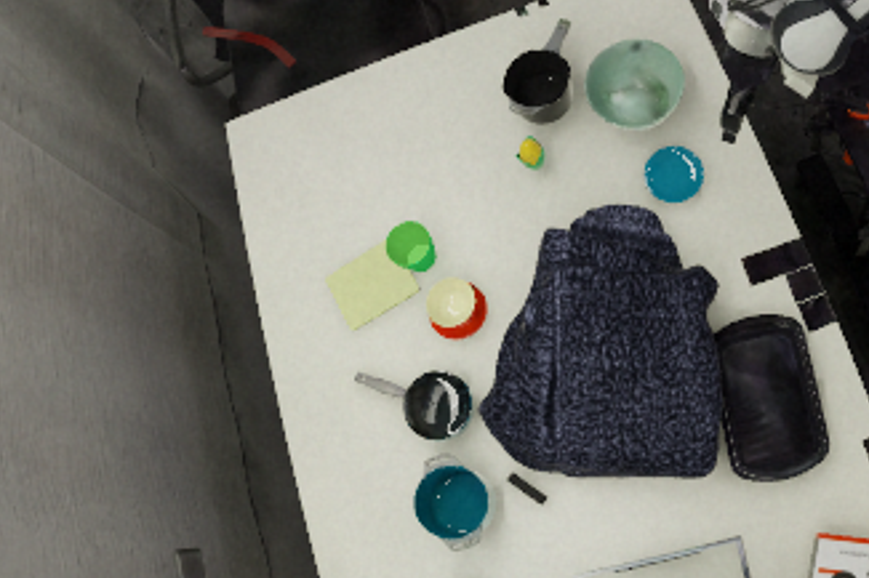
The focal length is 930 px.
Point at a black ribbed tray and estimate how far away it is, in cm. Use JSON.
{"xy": [774, 427], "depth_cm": 132.7}
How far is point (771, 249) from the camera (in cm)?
143.8
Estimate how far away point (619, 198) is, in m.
1.531
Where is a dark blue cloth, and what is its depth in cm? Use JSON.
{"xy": [641, 368], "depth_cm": 127.1}
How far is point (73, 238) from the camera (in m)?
1.503
